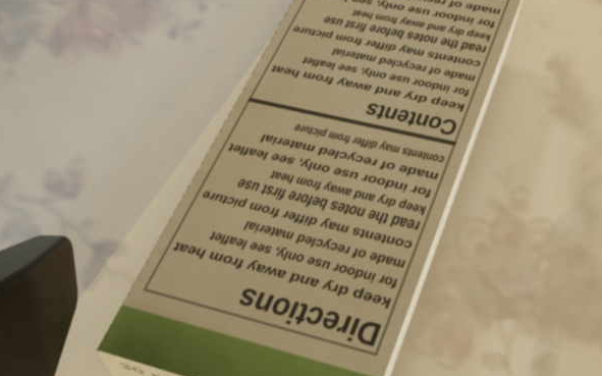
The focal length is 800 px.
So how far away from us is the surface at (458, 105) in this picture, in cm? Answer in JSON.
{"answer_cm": 15.0}
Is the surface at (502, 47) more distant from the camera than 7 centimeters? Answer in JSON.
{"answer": true}
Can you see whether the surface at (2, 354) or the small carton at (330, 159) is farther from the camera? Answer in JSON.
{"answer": "small carton at (330, 159)"}
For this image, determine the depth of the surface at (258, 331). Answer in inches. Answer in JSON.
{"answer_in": 5.1}
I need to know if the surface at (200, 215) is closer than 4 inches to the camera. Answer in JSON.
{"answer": false}
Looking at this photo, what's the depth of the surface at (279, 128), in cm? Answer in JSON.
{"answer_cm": 15.1}
